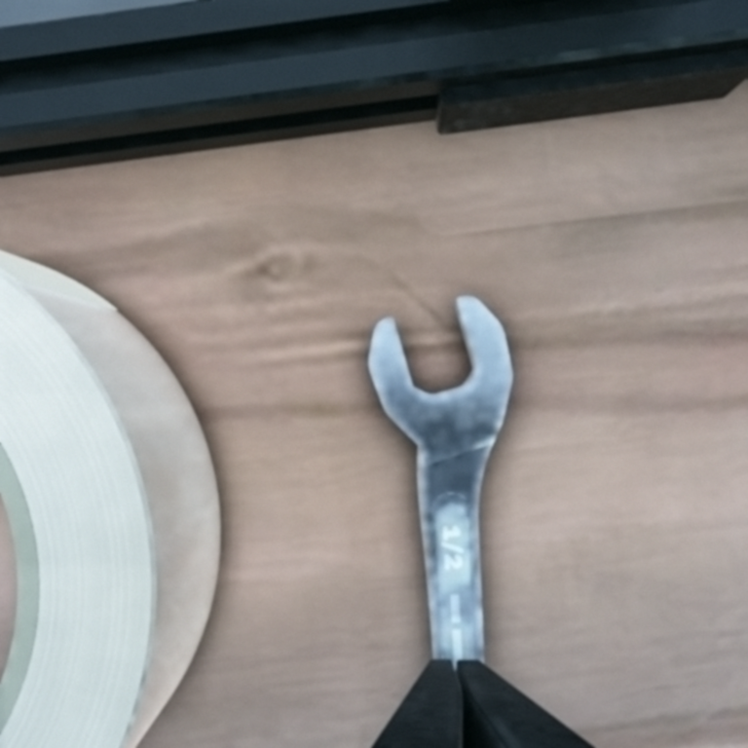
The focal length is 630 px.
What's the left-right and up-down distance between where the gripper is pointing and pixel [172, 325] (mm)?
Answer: 55 to the left, then 60 up
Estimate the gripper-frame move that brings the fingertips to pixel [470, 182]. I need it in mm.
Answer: 7 to the right, then 89 up, then 34 forward
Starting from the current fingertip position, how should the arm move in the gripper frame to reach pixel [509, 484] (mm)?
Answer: 14 to the right, then 28 up, then 29 forward
